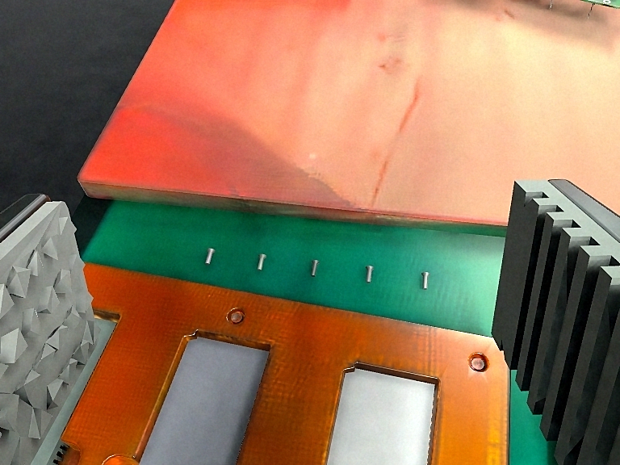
fingertips to the point at (411, 97): 14.3 in
gripper advance to level with the point at (589, 72): 14.4 in
the point at (144, 402) vertical misalignment, end effector frame: 6.0 in down
